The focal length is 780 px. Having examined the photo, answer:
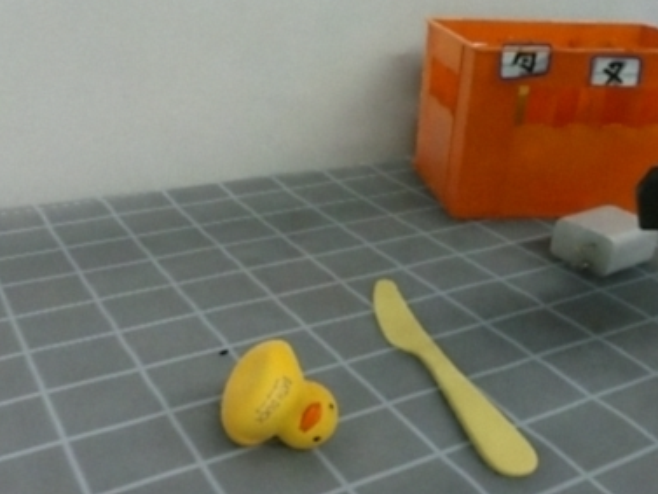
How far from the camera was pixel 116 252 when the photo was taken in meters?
0.503

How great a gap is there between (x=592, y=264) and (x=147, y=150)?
0.337 meters

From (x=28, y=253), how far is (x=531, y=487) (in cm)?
33.5

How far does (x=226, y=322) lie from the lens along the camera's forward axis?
0.432 meters

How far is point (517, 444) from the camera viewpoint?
0.342 metres

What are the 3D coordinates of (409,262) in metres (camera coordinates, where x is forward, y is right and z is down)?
(0.516, 0.052, 0.010)

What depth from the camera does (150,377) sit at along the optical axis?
1.244 ft

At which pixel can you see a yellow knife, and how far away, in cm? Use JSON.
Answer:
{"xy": [480, 418], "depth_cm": 35.7}

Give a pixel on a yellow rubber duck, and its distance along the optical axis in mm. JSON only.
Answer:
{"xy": [299, 421], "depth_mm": 323}

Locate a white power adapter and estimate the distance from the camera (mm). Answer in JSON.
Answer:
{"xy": [589, 248], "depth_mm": 505}

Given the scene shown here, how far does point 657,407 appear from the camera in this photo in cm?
38.7

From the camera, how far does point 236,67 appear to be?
0.612 meters

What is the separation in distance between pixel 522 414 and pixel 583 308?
12.5 centimetres

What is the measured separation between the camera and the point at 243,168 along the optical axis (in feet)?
2.138

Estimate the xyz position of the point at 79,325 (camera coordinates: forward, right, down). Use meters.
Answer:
(0.416, -0.136, 0.043)

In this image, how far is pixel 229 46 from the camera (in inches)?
23.69
